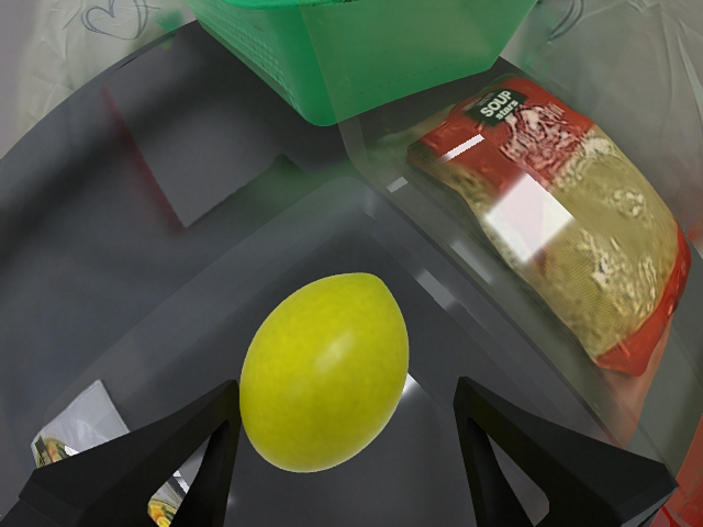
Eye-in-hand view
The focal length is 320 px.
Question: Question for the scene: gripper goes 200 millimeters ahead in its facing direction — is the surface at column 279, row 56 still beyond it? (yes/no)
Answer: No.

Question: For the fingertips to meet the surface at column 308, row 92, what sideways, vertical and forward/back shift is required?
Answer: Left by 21 millimeters, up by 112 millimeters and forward by 98 millimeters.

Question: Looking at this frame, how far are the fingertips from the surface at column 374, row 289?
Answer: 39 millimeters.

Question: how far to strafe and how far to raise or lower to aim at the surface at column 279, row 56
Answer: Left by 34 millimeters and up by 129 millimeters.

